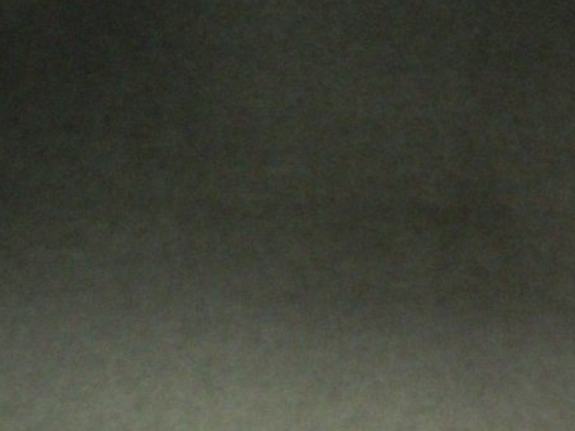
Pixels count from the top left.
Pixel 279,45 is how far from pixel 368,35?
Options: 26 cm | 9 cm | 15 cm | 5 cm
9 cm
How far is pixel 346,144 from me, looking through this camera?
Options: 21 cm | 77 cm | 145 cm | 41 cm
77 cm
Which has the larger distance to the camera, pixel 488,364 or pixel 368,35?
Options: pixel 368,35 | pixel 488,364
pixel 368,35
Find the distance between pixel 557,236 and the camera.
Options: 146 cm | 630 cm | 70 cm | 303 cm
70 cm
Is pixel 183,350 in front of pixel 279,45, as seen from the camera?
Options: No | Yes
Yes
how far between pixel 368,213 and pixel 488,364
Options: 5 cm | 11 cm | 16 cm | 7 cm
16 cm
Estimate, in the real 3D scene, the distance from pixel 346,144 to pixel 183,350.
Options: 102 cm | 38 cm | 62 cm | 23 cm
23 cm
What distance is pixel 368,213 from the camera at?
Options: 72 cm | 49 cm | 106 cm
72 cm
